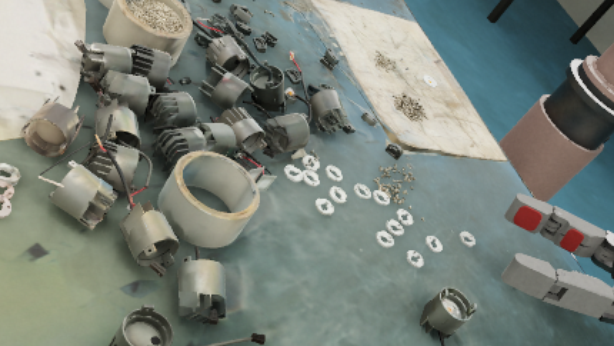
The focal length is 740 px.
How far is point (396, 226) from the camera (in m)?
0.956
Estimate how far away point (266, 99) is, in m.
0.938
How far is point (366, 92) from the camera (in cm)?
112.8
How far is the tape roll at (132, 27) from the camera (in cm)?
83.8
